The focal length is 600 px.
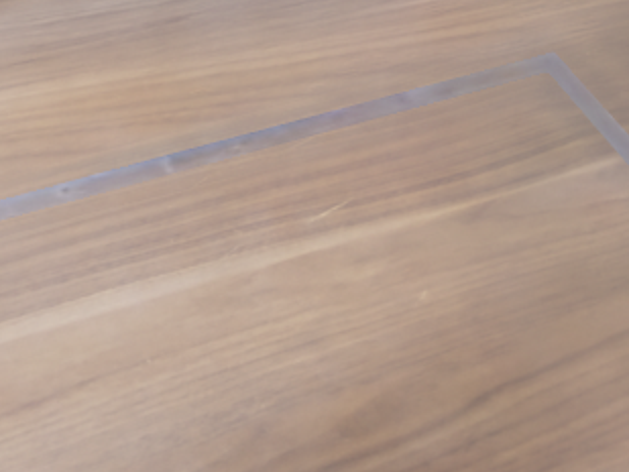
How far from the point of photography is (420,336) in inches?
12.60

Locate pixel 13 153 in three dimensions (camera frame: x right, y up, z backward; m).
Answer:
(-0.183, 0.048, -0.350)

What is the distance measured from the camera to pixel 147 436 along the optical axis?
0.879 feet

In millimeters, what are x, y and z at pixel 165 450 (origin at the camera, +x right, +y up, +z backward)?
(-71, -101, -266)

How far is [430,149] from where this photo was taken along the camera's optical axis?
0.40 m

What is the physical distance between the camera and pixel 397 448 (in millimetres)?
284

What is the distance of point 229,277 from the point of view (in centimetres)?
32.3

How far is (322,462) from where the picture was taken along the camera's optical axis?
27.4 cm

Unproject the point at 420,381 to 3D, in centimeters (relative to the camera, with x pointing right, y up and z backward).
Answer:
(5.0, -7.5, -30.5)

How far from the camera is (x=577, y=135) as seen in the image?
0.42m

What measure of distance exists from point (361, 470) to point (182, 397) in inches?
3.59

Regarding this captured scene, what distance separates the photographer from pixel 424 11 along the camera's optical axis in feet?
1.56

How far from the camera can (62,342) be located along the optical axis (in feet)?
0.94
